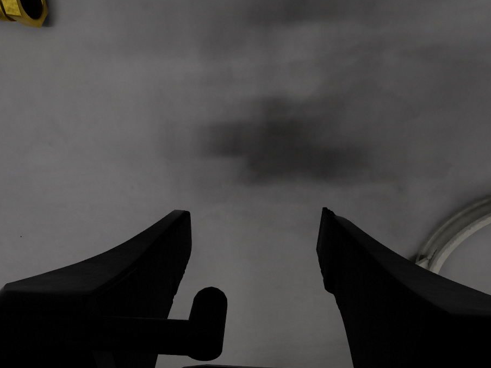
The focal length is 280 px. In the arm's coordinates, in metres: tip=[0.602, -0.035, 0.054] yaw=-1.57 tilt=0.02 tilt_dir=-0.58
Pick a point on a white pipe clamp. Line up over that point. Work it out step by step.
White pipe clamp: pixel (486, 210)
Where the gripper would land: (254, 169)
Error right in the picture ≈ 0.161 m
Error up in the picture ≈ -0.022 m
Picture right, in the arm's axes = (cos(yaw), sin(yaw)) = (cos(-1.57), sin(-1.57)) = (0.001, -1.000)
Picture up, in the arm's axes = (-sin(yaw), cos(yaw)) = (1.000, 0.001)
Move = error right × picture right + error up × picture up = 0.161 × (0.001, -1.000) + (-0.022) × (1.000, 0.001) = (-0.022, -0.161) m
Target = tip + move = (0.602, -0.035) + (-0.022, -0.161) = (0.580, -0.196) m
Distance to move = √((-0.022)² + (-0.161)²) = 0.162 m
Lined up before the move (within 0.02 m)? 0.162 ≥ 0.02, so no
